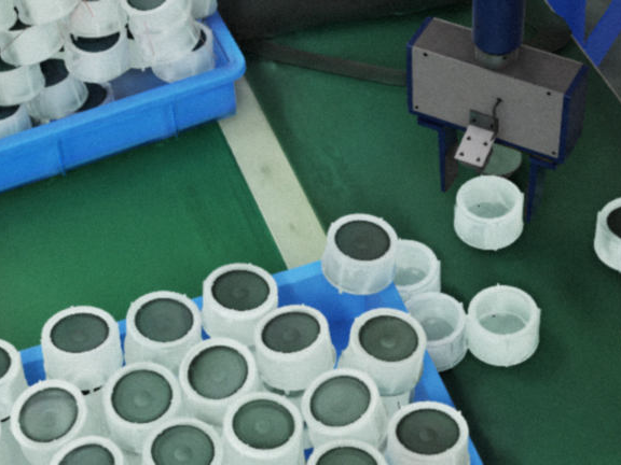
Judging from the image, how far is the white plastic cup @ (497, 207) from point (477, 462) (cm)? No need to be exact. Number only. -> 35
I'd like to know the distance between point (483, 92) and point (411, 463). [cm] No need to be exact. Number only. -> 35
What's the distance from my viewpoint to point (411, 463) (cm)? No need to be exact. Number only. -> 112
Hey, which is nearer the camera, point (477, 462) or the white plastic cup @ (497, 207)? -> point (477, 462)
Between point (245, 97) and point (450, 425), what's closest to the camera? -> point (450, 425)
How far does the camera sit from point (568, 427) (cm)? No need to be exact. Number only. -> 129
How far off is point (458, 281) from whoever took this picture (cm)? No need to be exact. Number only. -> 140
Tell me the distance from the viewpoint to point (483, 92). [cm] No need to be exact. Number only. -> 128
